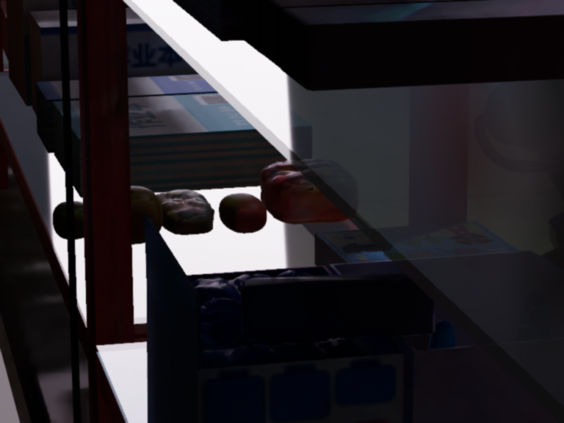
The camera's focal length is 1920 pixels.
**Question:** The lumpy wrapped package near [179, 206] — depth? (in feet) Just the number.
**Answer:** 5.9

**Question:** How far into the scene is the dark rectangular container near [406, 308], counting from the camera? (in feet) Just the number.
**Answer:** 3.4

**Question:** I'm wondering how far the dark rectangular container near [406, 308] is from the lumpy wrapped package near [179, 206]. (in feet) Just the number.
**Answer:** 2.6

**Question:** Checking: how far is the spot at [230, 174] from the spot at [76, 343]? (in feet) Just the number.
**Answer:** 1.6

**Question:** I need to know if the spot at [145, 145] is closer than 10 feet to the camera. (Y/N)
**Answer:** Y

